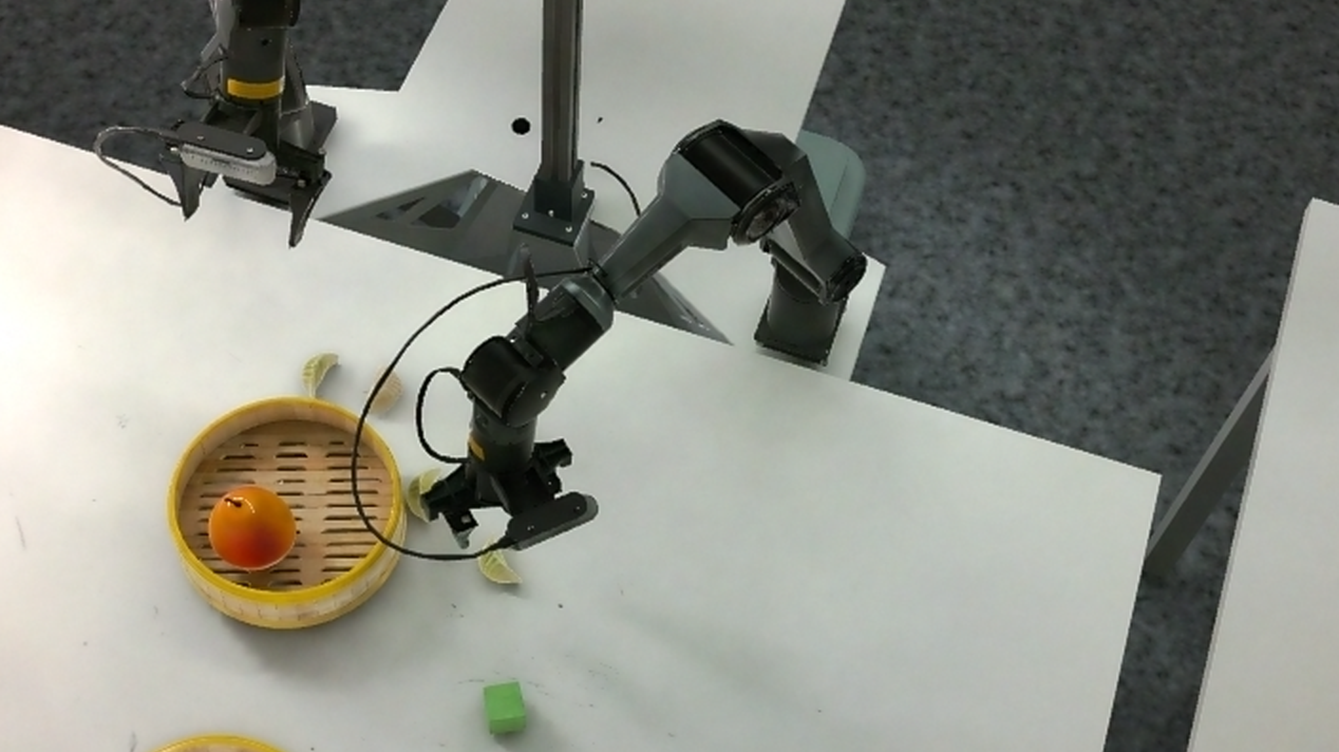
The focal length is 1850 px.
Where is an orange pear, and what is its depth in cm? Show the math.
Location: (253, 511)
Edge pixels: (222, 499), (280, 558)
Span in the image = √((280 - 222)² + (558 - 499)²) = 83 px
True span ≈ 7.8 cm
Depth = focal length · true span / span in the image = 1850 · 7.8 / 83 = 173.9 cm
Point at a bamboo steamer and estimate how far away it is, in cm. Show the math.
Location: (304, 414)
Edge pixels: (243, 406), (310, 624)
Span in the image = √((310 - 243)² + (624 - 406)²) = 228 px
True span ≈ 22.8 cm
Depth = focal length · true span / span in the image = 1850 · 22.8 / 228 = 185.0 cm
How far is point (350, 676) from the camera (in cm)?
173.8
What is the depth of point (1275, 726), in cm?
176.0
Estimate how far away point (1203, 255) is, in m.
2.961
